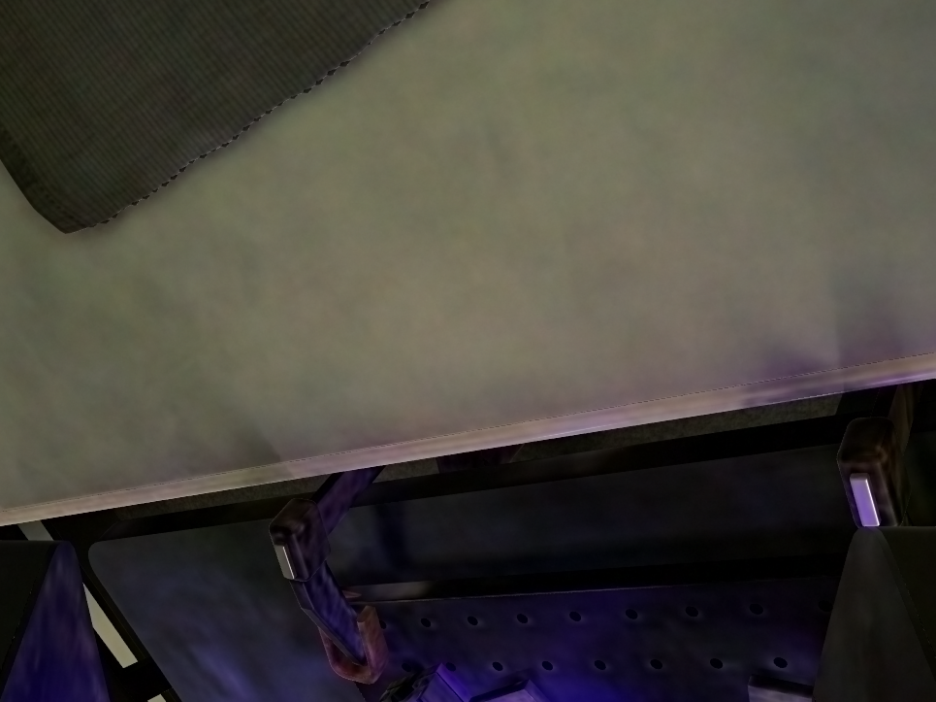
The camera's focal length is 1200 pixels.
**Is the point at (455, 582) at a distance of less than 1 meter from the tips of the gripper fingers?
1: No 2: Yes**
2: Yes

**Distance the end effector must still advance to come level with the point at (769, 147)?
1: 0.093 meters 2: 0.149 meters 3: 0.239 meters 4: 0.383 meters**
3: 0.239 meters

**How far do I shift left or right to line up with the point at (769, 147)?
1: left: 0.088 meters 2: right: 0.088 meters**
2: right: 0.088 meters

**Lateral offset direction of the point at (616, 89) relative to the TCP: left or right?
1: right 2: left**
1: right

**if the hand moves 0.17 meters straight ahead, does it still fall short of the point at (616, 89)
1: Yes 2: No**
1: Yes

